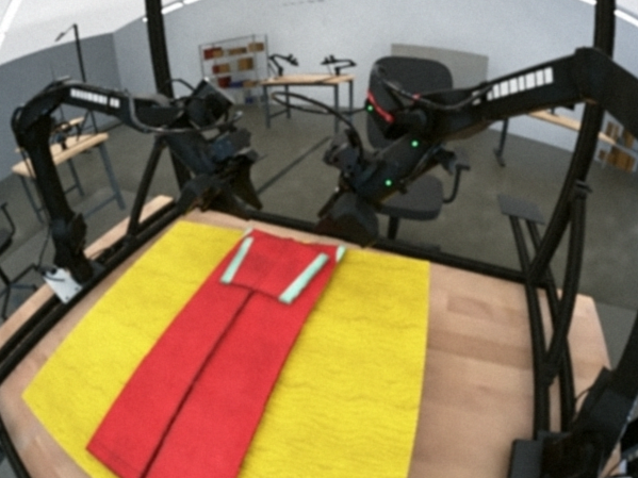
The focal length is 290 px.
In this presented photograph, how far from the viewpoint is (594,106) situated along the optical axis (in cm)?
25.6

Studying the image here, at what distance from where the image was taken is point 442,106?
24.8cm

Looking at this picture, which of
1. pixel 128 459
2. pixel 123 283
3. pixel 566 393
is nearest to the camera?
pixel 128 459

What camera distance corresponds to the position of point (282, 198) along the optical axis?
7.698ft

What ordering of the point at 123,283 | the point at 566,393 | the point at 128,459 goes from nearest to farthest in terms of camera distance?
the point at 128,459 < the point at 566,393 < the point at 123,283

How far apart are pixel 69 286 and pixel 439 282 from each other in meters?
0.778

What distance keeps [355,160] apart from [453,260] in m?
0.327

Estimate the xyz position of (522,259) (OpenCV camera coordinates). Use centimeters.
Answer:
(44.2, 4.4, 53.0)

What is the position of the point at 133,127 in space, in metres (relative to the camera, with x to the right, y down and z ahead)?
(-0.287, -0.174, 0.369)

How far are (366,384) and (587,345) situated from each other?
0.448 metres

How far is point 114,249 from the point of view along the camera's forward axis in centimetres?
60.6

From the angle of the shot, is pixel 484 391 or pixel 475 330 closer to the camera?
pixel 484 391

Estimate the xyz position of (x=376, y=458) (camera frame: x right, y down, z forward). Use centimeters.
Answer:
(5.5, 20.6, 21.8)

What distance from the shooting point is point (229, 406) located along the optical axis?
256 millimetres

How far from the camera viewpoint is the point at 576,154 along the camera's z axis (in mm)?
324

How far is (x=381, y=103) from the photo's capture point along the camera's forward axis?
13.99 inches

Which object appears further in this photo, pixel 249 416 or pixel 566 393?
pixel 566 393

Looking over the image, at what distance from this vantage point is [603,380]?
168 mm

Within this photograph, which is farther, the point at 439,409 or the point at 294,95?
the point at 439,409

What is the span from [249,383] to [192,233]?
338mm

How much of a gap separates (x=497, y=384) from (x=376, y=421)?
0.225 m

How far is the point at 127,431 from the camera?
8.48 inches

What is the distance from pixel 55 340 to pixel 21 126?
406 millimetres
